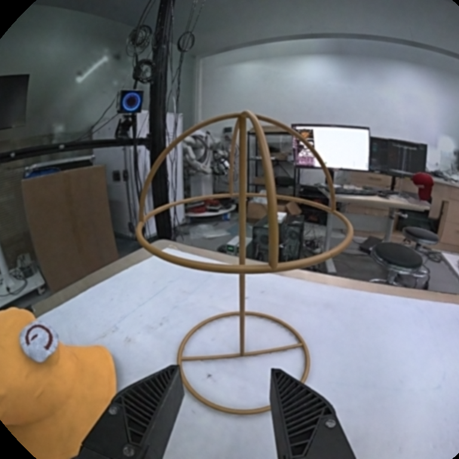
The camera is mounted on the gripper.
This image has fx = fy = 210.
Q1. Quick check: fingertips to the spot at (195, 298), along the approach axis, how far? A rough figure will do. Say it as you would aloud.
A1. twenty-three centimetres

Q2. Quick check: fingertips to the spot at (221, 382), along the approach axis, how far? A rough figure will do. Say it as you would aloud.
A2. eight centimetres

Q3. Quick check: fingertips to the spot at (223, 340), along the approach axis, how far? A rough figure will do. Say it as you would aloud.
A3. fourteen centimetres

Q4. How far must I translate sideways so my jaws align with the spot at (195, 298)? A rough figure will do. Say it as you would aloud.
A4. left eight centimetres

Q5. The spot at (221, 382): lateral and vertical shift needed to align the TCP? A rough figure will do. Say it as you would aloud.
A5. left two centimetres; down eight centimetres

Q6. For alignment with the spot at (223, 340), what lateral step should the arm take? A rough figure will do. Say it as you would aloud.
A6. left two centimetres

